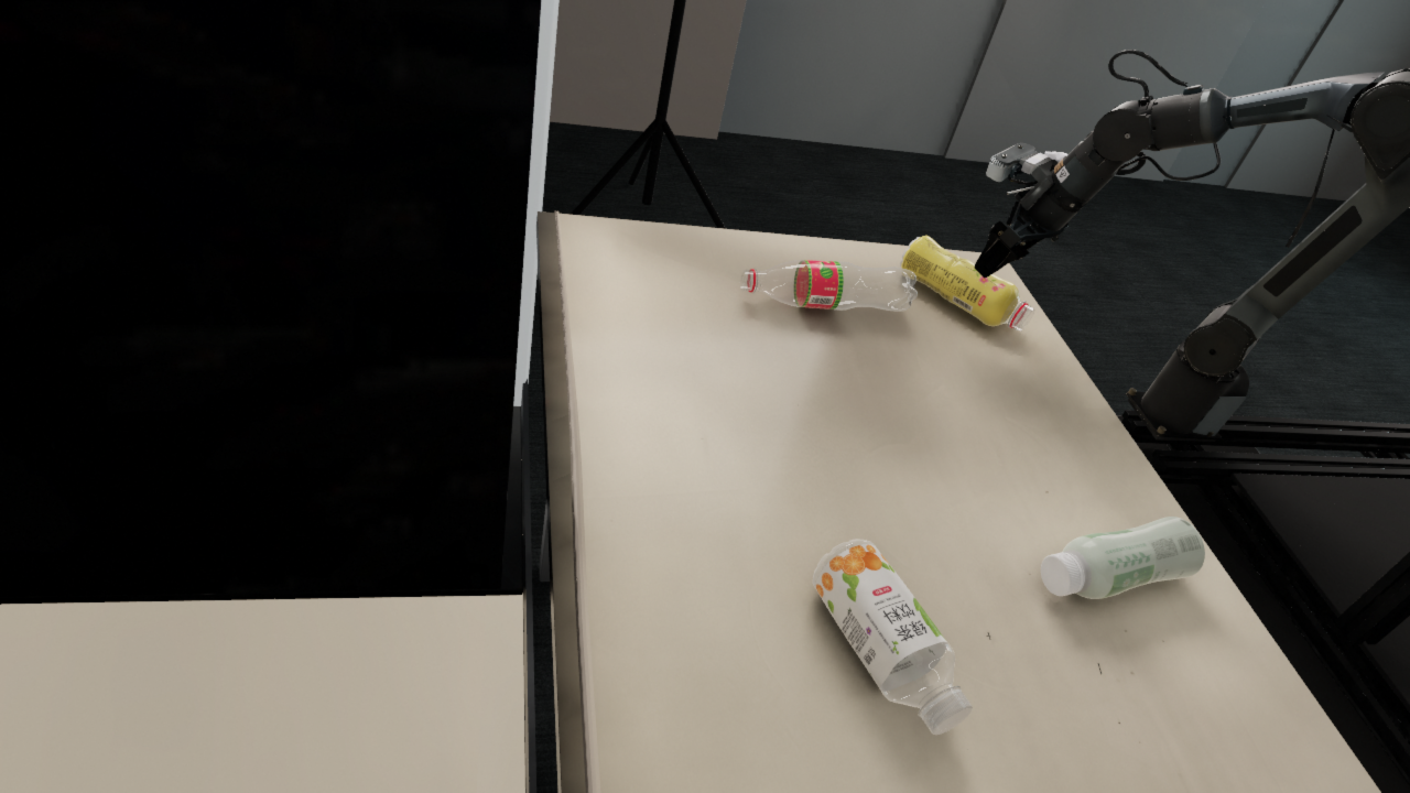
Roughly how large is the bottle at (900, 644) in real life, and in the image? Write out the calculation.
Physical span ≈ 15.5 cm
Endpoints: (835, 547), (938, 702)
Apparent span = √((938 - 835)² + (702 - 547)²) = 186 px
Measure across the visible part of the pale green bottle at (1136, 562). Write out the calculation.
Physical span ≈ 5.6 cm
Endpoints: (1128, 528), (1142, 584)
Apparent span = √((1142 - 1128)² + (584 - 528)²) = 58 px
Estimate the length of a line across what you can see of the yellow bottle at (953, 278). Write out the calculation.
Physical span ≈ 19.3 cm
Endpoints: (905, 251), (1029, 320)
Apparent span = √((1029 - 905)² + (320 - 251)²) = 142 px
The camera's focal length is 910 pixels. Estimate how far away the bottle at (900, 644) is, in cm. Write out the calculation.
Distance from the camera = focal length · physical span / apparent span = 910 · 15.5 / 186 = 75.8 cm
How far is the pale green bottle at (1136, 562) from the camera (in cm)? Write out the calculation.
Distance from the camera = focal length · physical span / apparent span = 910 · 5.6 / 58 = 87.9 cm
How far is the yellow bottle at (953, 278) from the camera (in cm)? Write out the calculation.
Distance from the camera = focal length · physical span / apparent span = 910 · 19.3 / 142 = 123.7 cm
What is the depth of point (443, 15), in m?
0.986
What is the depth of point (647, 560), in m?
0.845
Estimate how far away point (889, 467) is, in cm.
100.3
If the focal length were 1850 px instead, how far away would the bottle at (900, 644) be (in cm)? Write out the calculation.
Distance from the camera = focal length · physical span / apparent span = 1850 · 15.5 / 186 = 154.2 cm
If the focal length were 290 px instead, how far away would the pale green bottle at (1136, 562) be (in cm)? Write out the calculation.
Distance from the camera = focal length · physical span / apparent span = 290 · 5.6 / 58 = 28.0 cm
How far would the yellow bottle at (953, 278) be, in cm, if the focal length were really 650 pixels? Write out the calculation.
Distance from the camera = focal length · physical span / apparent span = 650 · 19.3 / 142 = 88.3 cm
